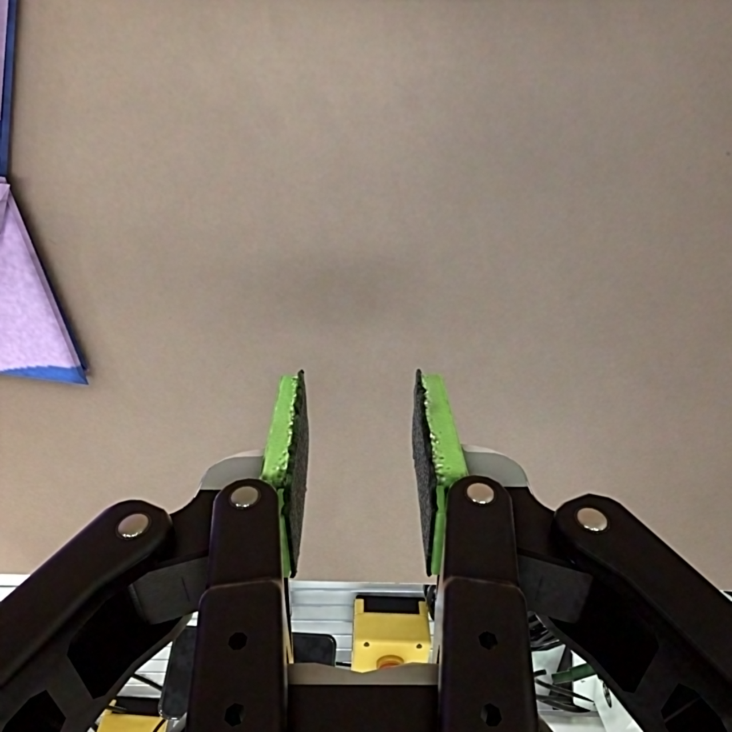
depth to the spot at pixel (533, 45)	17.8 cm
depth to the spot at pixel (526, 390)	25.0 cm
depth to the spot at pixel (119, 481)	27.9 cm
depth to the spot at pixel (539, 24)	17.5 cm
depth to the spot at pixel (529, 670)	6.8 cm
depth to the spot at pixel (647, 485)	28.0 cm
